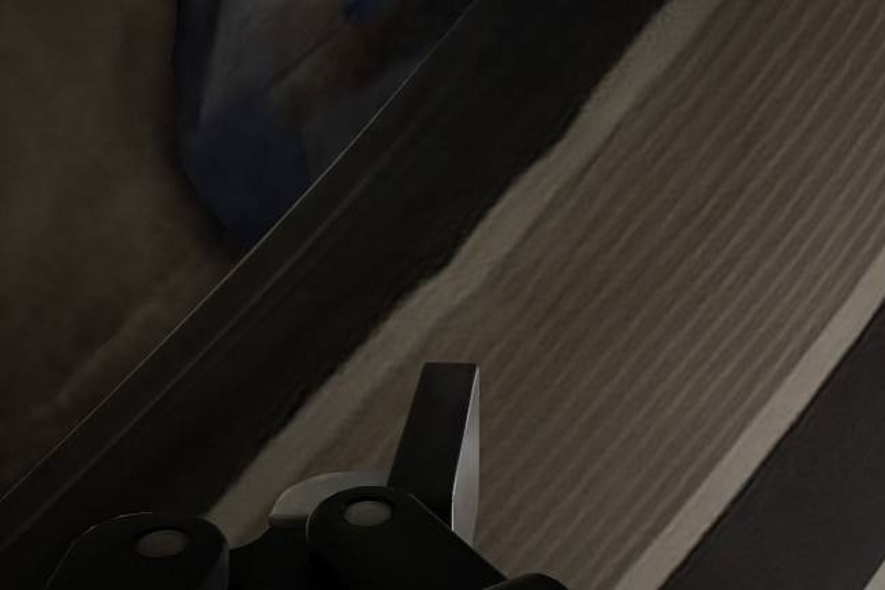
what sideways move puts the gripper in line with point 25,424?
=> left by 198 mm
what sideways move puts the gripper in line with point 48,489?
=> left by 165 mm
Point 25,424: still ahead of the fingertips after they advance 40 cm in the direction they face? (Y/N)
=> N
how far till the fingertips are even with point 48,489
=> 121 mm
